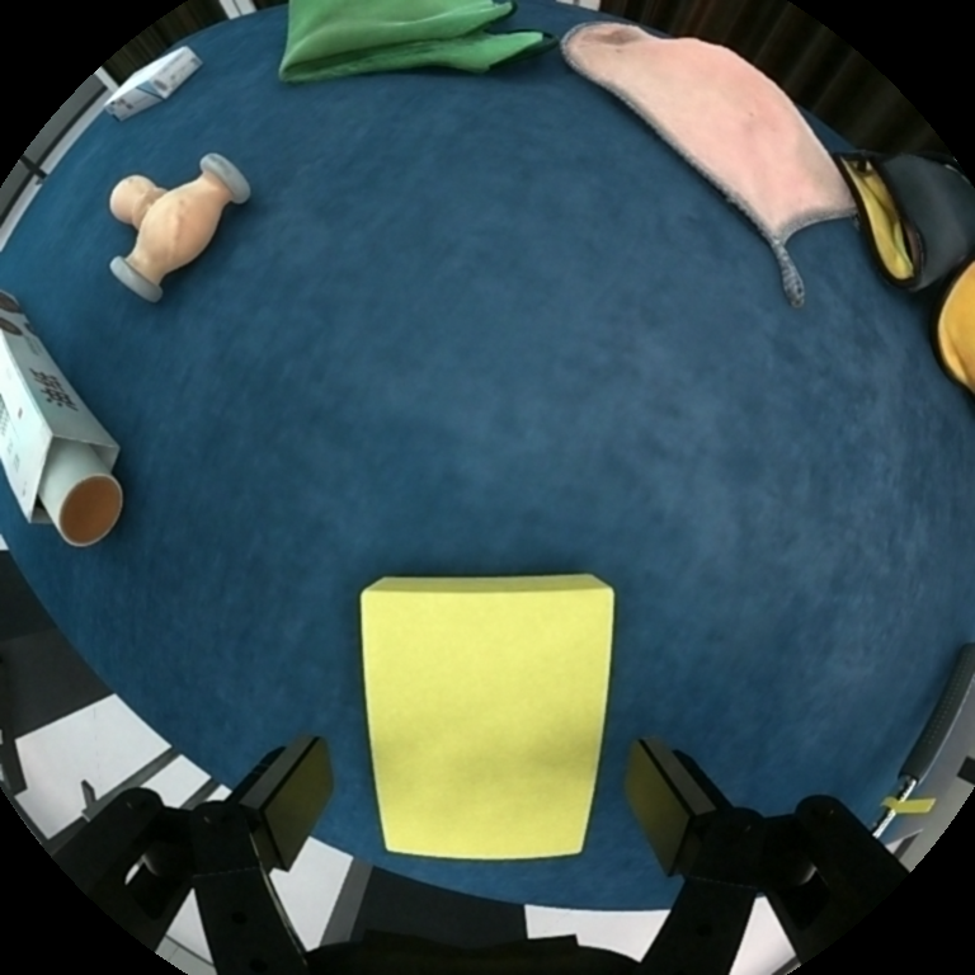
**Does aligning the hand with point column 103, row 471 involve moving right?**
nope

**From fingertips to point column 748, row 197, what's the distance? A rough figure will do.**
about 10 in

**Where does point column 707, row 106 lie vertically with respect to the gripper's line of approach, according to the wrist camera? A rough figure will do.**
11 in up

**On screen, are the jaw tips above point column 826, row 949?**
yep

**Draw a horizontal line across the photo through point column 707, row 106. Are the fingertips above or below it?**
below

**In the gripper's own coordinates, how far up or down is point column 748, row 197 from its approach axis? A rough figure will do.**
9 in up

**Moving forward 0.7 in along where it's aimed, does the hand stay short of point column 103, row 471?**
nope

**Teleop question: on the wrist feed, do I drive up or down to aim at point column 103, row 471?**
up

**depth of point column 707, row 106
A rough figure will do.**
about 5 in

